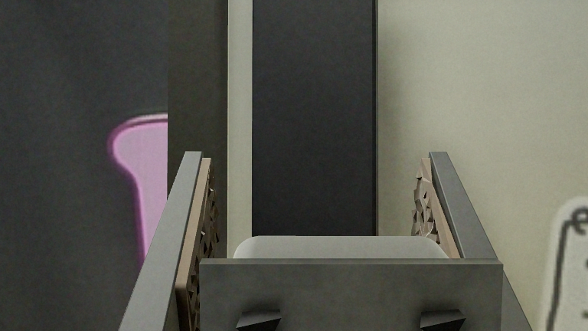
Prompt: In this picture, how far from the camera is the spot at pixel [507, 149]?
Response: ~18.7 cm.

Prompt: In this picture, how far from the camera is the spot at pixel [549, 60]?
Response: ~18.5 cm.

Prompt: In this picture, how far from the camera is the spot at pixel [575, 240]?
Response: ~18.2 cm.

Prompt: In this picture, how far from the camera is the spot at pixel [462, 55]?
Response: ~19.2 cm.

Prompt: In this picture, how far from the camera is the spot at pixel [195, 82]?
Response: ~21.1 cm.

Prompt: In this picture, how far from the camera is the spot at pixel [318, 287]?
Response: ~6.2 cm.

